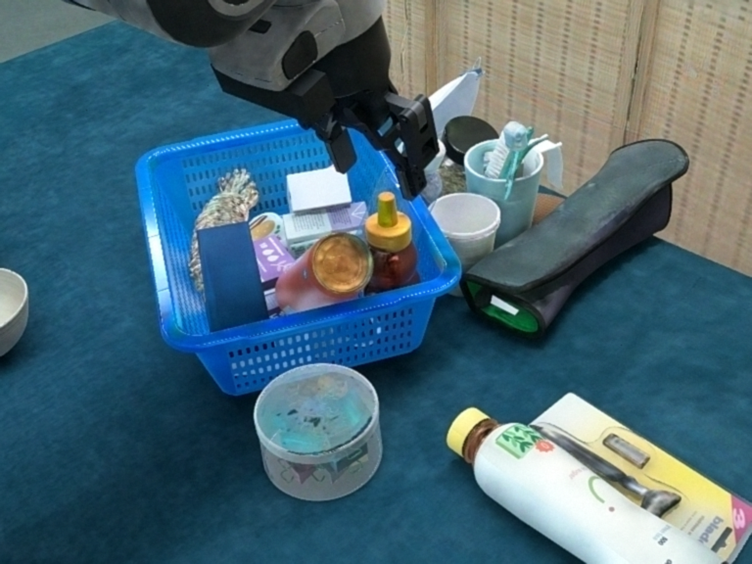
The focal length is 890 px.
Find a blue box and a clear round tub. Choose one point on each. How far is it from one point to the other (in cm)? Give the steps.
Blue box: at (229, 305), depth ≈ 78.9 cm
Clear round tub: at (302, 481), depth ≈ 71.3 cm
Offset in the image plane ≈ 15.6 cm
Depth offset = 78.9 - 71.3 = 7.6 cm
Straight-line distance = √(offset in the image plane² + depth offset²) = √(15.6² + 7.6²) = 17.4 cm
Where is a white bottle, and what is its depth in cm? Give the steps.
Location: (532, 472)
Opposite edges: (565, 549), (609, 484)
Span in the image = √((609 - 565)² + (549 - 484)²) = 78 px
Actual span ≈ 5.7 cm
Depth = focal length · actual span / span in the image = 890 · 5.7 / 78 = 65.0 cm
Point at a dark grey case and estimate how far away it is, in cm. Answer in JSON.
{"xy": [534, 263], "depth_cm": 85.0}
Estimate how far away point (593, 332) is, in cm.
86.5
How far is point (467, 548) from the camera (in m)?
0.686
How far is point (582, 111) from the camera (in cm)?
171.1
